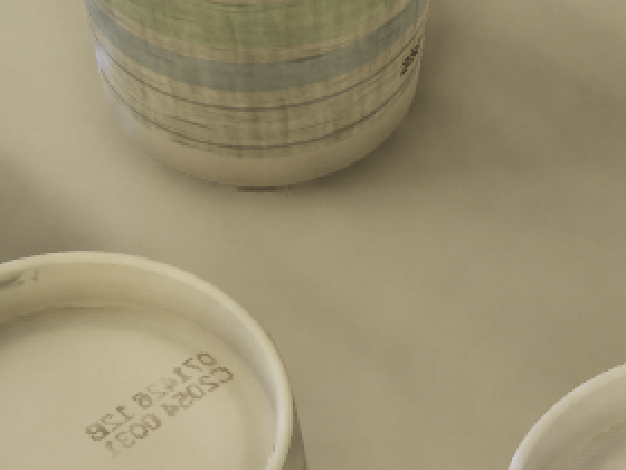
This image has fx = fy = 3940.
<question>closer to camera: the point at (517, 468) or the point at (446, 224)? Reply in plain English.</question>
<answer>Pretty sure it's the point at (517, 468).</answer>
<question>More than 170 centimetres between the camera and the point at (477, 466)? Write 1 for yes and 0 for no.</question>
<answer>0</answer>
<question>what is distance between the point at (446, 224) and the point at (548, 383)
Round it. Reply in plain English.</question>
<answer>I get 4 centimetres.</answer>
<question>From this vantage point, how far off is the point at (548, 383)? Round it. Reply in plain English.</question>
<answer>That's 68 centimetres.</answer>
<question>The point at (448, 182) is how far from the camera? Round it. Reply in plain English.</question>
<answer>71 centimetres, roughly.</answer>
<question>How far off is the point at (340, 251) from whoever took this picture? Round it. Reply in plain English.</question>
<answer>Around 70 centimetres.</answer>
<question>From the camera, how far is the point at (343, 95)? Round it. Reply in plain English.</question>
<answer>It's about 70 centimetres away.</answer>
